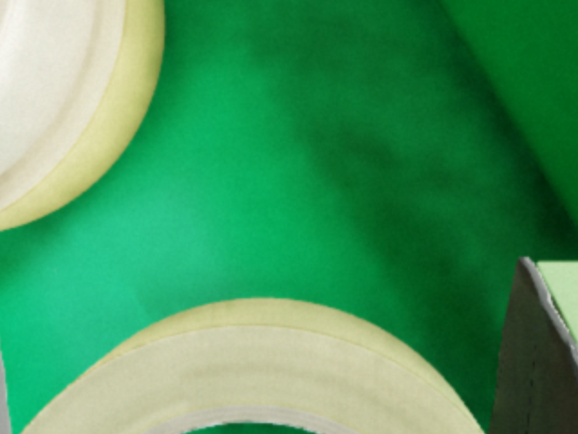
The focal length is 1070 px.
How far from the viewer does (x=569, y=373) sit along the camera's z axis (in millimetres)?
69

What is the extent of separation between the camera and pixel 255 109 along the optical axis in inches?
9.79

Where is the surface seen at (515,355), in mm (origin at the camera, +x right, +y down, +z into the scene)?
(18, 11, 83)

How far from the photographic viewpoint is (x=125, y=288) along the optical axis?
0.251 metres

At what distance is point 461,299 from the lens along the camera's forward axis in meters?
0.249

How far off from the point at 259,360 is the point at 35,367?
7.4cm

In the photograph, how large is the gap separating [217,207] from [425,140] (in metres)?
0.051

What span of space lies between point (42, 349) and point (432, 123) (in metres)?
0.105

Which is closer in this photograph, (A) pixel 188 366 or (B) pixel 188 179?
(A) pixel 188 366

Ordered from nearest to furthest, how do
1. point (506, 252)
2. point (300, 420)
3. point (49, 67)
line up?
point (49, 67) → point (300, 420) → point (506, 252)

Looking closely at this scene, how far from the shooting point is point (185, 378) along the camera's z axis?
7.98 inches

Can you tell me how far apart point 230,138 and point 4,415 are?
0.542 feet

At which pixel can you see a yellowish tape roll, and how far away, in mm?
(0, 203), 200 mm

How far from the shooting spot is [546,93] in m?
0.211

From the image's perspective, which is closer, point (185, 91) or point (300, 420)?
point (300, 420)

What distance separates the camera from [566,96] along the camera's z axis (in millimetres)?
201

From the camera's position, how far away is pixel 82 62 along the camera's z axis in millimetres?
198

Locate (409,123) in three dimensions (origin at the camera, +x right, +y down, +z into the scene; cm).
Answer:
(2.8, -2.1, 24.8)
